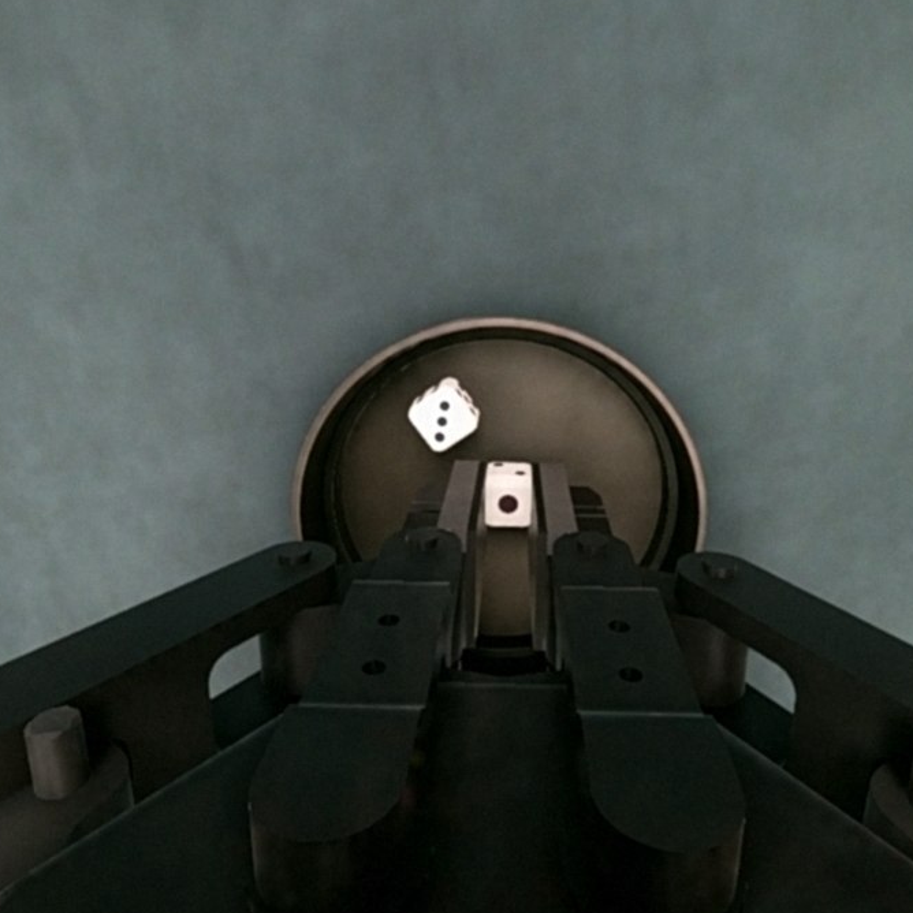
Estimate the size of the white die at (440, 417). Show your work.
Physical size ~ 1.3 cm
Edges: (419, 433), (468, 397)
Size in the image = sqrt((468 - 419)**2 + (433 - 397)**2) = 61 px
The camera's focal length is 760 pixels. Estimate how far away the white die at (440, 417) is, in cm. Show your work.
Distance = focal length * physical size / size in the image = 760 * 1.3 / 61 = 16.2 cm
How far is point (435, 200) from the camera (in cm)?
15.3
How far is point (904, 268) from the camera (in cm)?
15.6
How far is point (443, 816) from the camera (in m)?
0.07
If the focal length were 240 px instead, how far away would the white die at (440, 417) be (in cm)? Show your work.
Distance = focal length * physical size / size in the image = 240 * 1.3 / 61 = 5.1 cm
